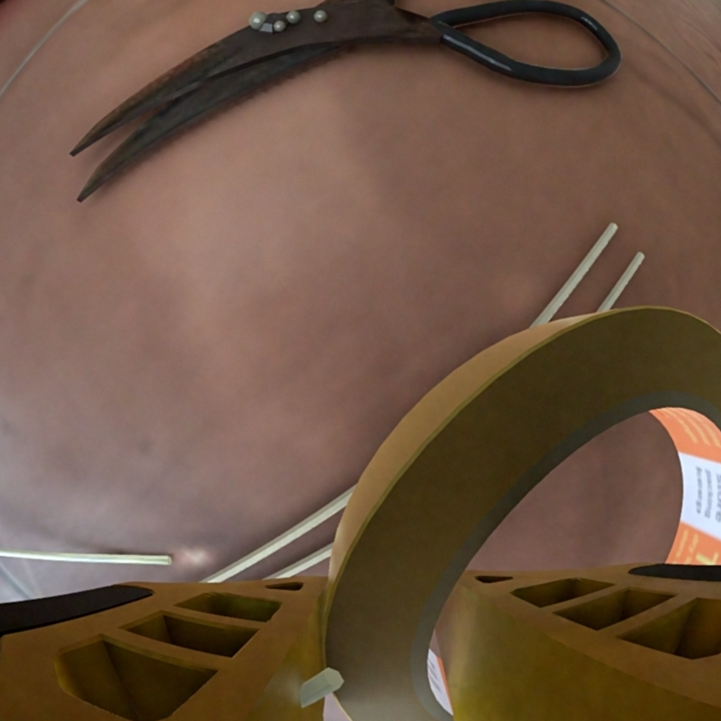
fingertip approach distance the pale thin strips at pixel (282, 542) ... 3 cm
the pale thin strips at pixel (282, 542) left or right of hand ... Left
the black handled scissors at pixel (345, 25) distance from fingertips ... 16 cm
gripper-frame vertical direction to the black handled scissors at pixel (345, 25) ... Up
